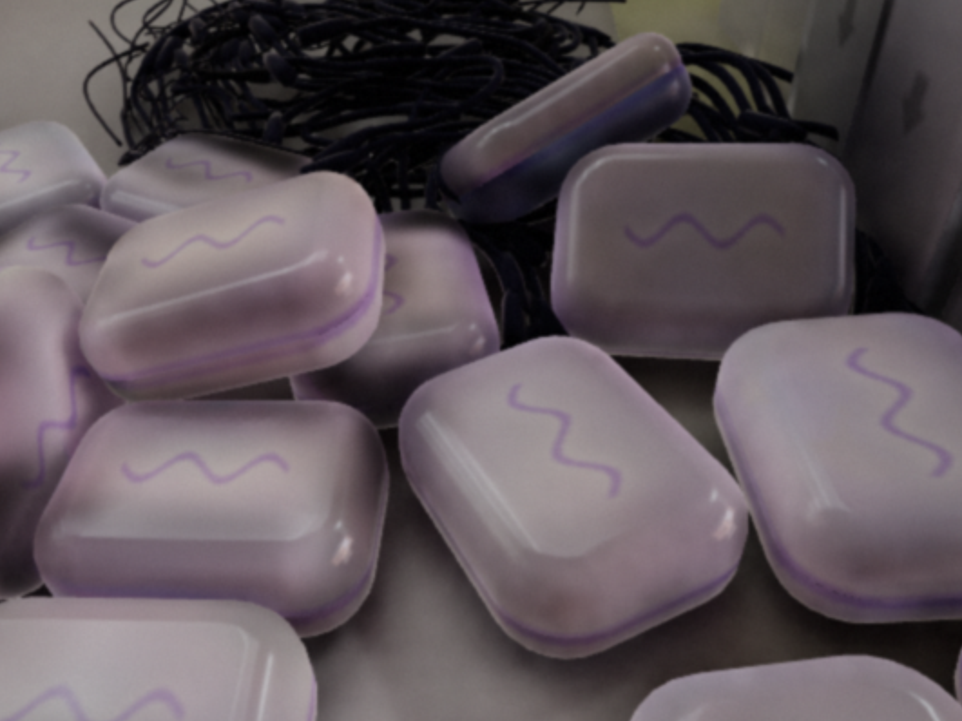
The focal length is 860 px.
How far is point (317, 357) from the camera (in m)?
0.164
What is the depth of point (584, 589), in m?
0.132
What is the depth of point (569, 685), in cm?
14.5
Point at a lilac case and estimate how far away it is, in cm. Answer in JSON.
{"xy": [870, 457], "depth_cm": 14.1}
